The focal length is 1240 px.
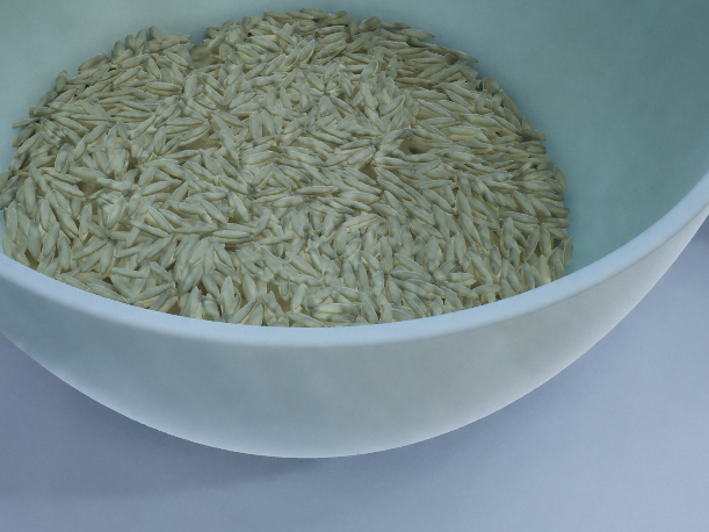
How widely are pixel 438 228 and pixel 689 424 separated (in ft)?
0.203

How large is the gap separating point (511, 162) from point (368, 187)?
0.108 feet

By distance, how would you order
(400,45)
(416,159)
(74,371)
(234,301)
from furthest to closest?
(400,45), (416,159), (234,301), (74,371)

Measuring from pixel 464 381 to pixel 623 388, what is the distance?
0.276ft

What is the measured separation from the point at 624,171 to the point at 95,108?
0.105 m

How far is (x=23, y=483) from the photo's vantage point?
0.228 metres

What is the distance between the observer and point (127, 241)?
22.9 cm

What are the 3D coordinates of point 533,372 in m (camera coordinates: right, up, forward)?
(0.026, -0.015, 0.180)

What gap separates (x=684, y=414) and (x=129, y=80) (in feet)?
0.430

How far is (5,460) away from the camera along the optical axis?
9.09 inches

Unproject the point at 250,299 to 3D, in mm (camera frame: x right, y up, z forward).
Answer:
(-18, -6, 220)

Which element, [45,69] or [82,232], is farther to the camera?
[45,69]

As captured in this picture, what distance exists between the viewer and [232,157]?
0.243m

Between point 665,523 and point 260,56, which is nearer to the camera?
point 665,523

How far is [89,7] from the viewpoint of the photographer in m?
0.259

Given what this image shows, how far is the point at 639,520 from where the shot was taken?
225mm

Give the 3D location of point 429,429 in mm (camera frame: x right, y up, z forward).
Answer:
(11, -25, 189)

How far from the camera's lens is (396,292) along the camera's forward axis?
22.4 cm

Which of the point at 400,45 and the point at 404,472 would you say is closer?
the point at 404,472

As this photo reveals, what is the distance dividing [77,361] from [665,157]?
11.2 centimetres

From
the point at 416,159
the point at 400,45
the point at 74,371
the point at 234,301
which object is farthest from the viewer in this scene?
the point at 400,45

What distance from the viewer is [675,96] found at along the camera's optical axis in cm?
22.5

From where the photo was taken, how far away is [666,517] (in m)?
0.226
